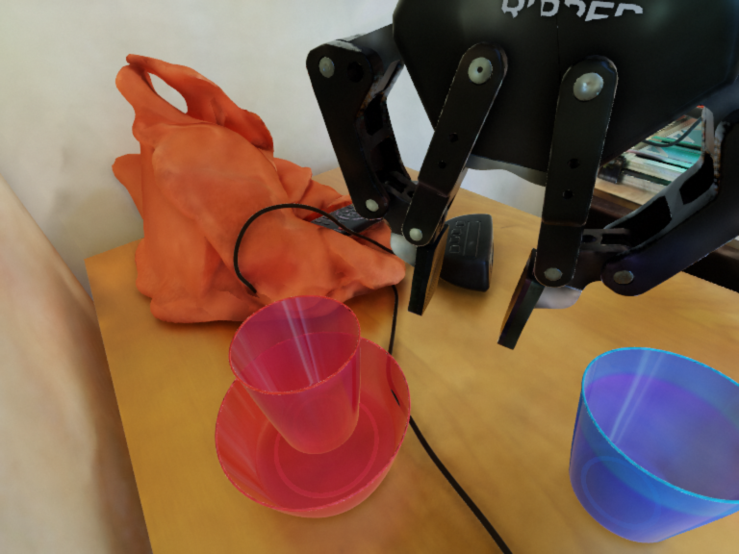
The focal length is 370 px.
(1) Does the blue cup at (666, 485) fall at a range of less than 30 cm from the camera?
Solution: yes
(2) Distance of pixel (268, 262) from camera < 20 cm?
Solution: no
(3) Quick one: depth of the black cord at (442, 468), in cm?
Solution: About 20.9 cm from the camera.
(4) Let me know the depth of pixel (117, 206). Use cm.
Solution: The depth is 54.6 cm.
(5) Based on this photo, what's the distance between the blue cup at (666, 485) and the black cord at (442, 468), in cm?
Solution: 10.2 cm or so.
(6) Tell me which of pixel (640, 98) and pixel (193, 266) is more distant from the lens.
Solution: Pixel (193, 266) lies farther out.
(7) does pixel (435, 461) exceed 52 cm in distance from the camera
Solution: no
